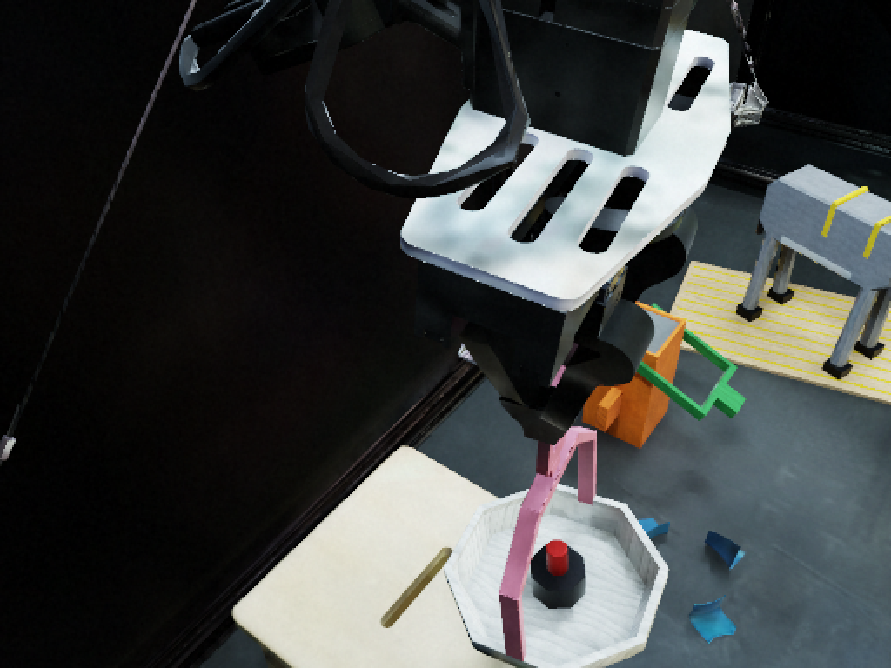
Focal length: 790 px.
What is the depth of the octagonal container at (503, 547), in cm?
36.7
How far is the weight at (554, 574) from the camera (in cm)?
34.5
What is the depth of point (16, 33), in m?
0.306
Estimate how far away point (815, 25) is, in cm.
99.5
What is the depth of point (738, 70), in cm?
106.0
